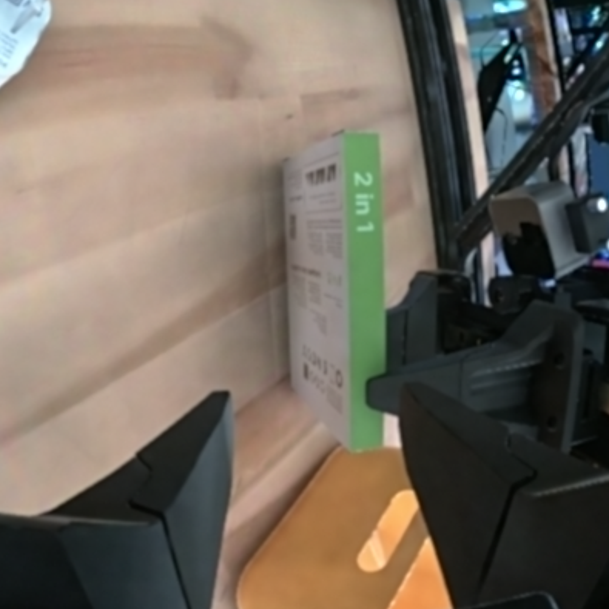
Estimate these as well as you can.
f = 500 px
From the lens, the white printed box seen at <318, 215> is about 19.1 centimetres away.
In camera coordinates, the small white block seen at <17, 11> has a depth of 9.5 centimetres.
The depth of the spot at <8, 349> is 13.4 centimetres.
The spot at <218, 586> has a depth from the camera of 21.8 centimetres.
